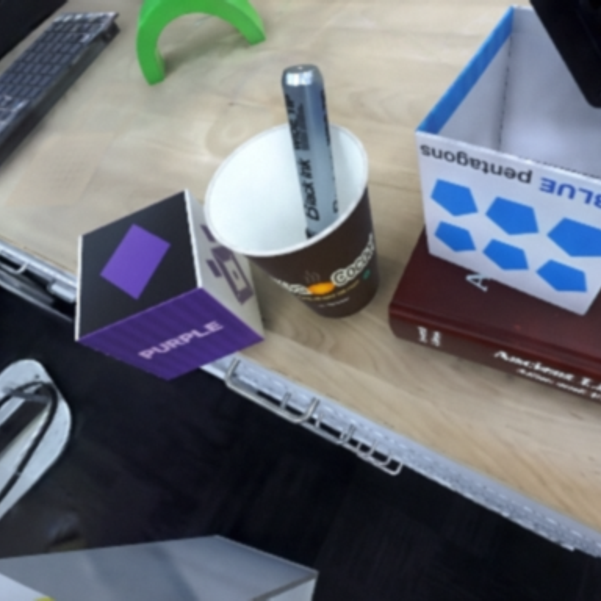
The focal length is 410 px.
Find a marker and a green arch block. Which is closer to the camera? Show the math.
Marker: pixel (309, 144), depth ≈ 21.3 cm
Green arch block: pixel (154, 13), depth ≈ 43.1 cm
Depths: 21.3 < 43.1
Closer to the camera: marker
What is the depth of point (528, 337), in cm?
21.5
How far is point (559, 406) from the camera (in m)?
0.235
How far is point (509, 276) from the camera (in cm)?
22.1
